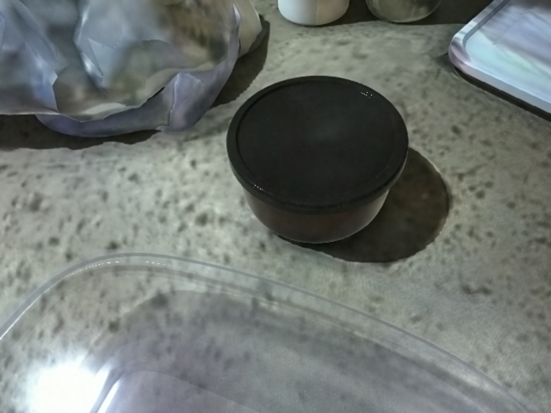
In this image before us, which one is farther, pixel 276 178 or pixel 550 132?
pixel 550 132

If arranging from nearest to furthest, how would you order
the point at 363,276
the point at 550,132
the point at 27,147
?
the point at 363,276 → the point at 550,132 → the point at 27,147

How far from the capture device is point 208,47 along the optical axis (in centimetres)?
29.9

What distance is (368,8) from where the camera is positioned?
385 millimetres

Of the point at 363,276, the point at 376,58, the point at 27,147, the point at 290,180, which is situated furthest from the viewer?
the point at 376,58

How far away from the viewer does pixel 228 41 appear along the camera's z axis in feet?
1.02

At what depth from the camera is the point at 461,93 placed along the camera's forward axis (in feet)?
1.03

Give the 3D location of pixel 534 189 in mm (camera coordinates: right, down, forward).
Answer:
(173, -11, 256)

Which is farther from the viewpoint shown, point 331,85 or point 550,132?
point 550,132

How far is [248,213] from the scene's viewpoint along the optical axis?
0.26 m

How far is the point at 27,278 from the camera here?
242mm

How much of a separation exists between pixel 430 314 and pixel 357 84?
0.14m

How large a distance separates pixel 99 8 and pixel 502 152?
0.973 feet

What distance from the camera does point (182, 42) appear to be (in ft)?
0.92

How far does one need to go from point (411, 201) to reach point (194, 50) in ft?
0.64

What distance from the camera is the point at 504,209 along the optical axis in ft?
0.82

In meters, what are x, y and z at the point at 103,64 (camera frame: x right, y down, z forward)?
(-0.116, -0.096, 0.258)

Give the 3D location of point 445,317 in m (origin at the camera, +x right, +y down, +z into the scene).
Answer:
(0.094, 0.062, 0.212)

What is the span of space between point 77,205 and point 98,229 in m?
0.03

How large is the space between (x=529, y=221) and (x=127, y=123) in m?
0.30

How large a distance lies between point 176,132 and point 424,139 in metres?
0.19

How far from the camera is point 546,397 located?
187 mm

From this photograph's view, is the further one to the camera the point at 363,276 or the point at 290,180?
the point at 363,276
